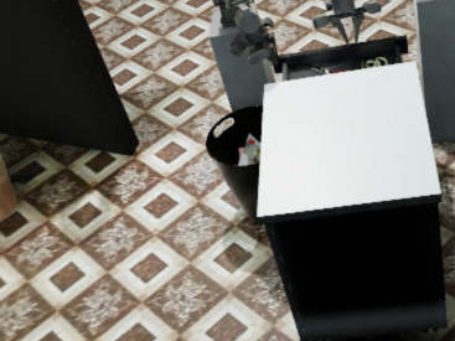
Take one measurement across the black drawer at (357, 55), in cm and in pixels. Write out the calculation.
Physical span ≈ 38.6 cm
Endpoints: (274, 69), (407, 48)
Apparent span = √((407 − 274)² + (69 − 48)²) = 135 px
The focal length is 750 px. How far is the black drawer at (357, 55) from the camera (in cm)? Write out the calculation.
Distance from the camera = focal length × physical span ÷ apparent span = 750 × 38.6 ÷ 135 = 214.4 cm
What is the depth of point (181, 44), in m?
3.294
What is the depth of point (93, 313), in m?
2.289
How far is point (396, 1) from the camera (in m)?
3.201
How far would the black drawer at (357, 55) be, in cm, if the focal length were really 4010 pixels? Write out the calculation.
Distance from the camera = focal length × physical span ÷ apparent span = 4010 × 38.6 ÷ 135 = 1146.6 cm
